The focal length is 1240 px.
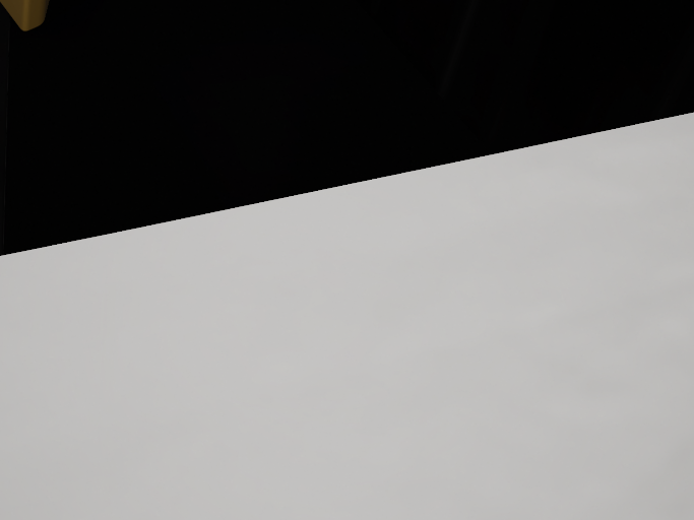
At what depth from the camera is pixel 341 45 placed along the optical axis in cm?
134.7

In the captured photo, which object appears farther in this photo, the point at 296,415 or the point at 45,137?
the point at 45,137

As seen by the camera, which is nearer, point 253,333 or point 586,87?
point 253,333

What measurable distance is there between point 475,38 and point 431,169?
2.825ft

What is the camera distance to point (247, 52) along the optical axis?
129.3 centimetres

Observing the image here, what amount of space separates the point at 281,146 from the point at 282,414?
834 millimetres

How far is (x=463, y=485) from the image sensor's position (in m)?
0.370

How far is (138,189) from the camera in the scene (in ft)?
3.599

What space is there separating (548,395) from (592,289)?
0.200 feet

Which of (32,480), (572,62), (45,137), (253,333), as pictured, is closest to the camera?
(32,480)

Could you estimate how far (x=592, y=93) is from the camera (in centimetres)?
120.2

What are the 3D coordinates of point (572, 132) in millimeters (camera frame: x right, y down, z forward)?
(224, -127, 1235)

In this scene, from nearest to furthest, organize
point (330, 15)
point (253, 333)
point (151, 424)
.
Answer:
point (151, 424) → point (253, 333) → point (330, 15)

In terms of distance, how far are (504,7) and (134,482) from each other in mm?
1001

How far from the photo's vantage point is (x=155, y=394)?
0.367 m

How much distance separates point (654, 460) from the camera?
15.63 inches

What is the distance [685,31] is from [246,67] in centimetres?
43.9

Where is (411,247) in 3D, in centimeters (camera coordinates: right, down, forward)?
(2.3, -0.5, 44.5)

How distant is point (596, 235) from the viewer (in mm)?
477

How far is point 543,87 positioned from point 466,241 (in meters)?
0.799

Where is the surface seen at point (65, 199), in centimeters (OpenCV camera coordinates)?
(-24.2, -5.2, 106.5)

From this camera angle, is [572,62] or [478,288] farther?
[572,62]

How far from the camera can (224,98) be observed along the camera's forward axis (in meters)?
1.226
